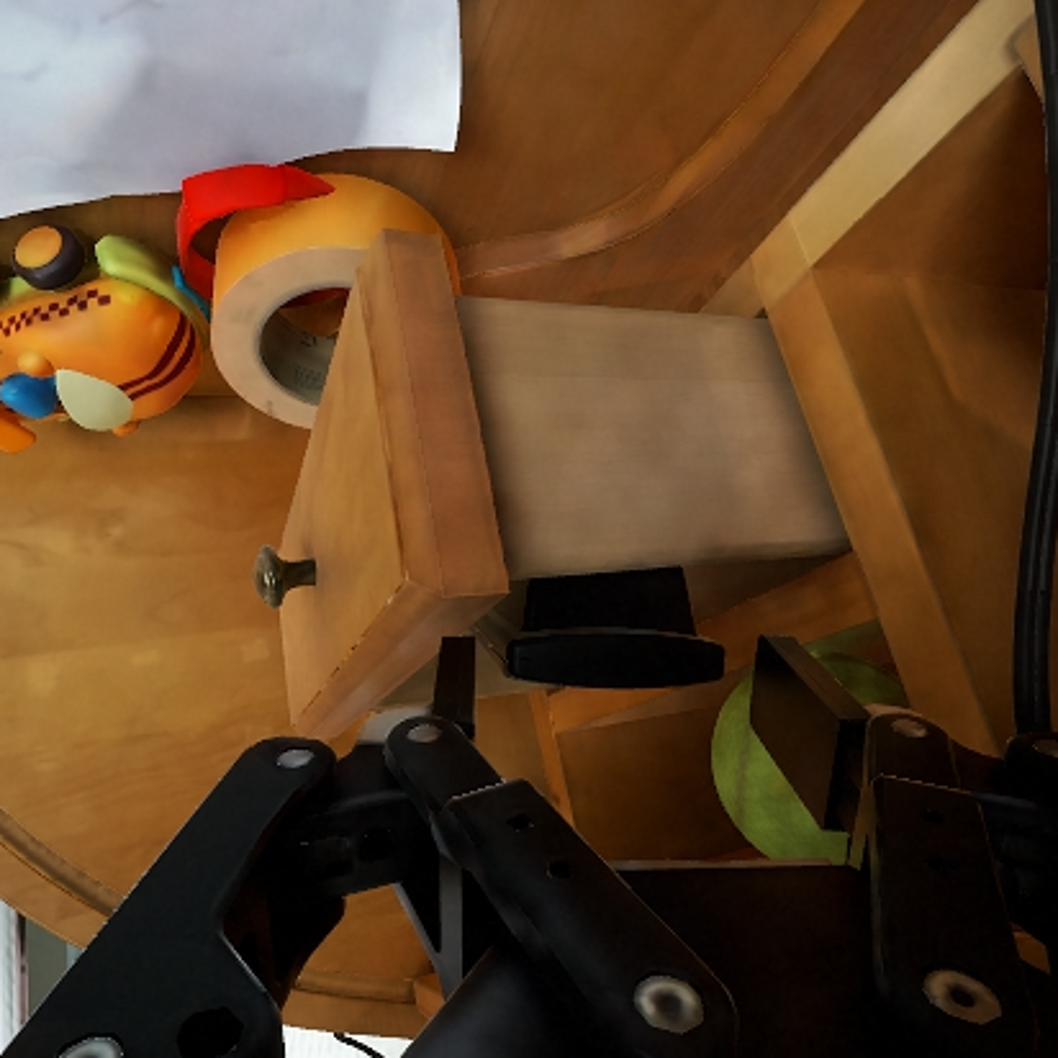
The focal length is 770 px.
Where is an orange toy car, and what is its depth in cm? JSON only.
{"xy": [83, 360], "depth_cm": 33.4}
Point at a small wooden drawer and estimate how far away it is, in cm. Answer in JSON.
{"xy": [520, 419], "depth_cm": 17.3}
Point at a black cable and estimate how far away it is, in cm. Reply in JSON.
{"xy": [1025, 694], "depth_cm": 13.4}
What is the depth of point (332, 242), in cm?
31.3
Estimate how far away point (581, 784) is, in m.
0.353
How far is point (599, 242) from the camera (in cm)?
39.5
